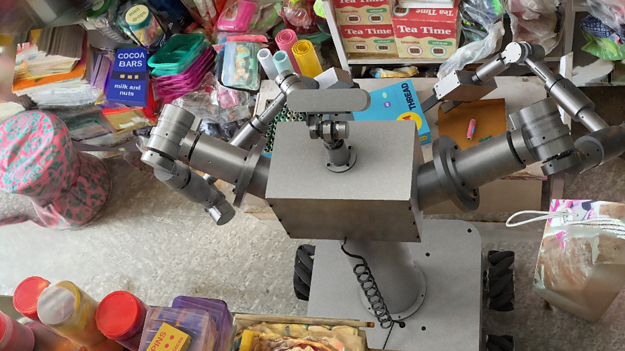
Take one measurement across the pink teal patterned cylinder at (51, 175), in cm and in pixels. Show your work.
Real size ≈ 48.2 cm
Edge pixels: (1, 125), (94, 218)
Apparent size = √((94 − 1)² + (218 − 125)²) = 132 px
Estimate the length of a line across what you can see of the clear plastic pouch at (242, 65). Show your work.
Real size ≈ 17.1 cm
Edge pixels: (240, 87), (247, 35)
Apparent size = √((247 − 240)² + (87 − 35)²) = 52 px
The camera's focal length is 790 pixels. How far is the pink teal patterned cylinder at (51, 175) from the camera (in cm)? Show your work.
Depth = focal length × real size / apparent size = 790 × 48.2 / 132 = 288.5 cm
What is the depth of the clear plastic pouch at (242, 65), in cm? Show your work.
Depth = focal length × real size / apparent size = 790 × 17.1 / 52 = 259.8 cm
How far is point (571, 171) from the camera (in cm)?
156.1
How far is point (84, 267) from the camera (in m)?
2.92
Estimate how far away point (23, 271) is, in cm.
298.3
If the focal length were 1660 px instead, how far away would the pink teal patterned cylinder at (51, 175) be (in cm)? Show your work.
Depth = focal length × real size / apparent size = 1660 × 48.2 / 132 = 606.2 cm
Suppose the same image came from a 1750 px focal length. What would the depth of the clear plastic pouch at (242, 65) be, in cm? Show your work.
Depth = focal length × real size / apparent size = 1750 × 17.1 / 52 = 575.5 cm
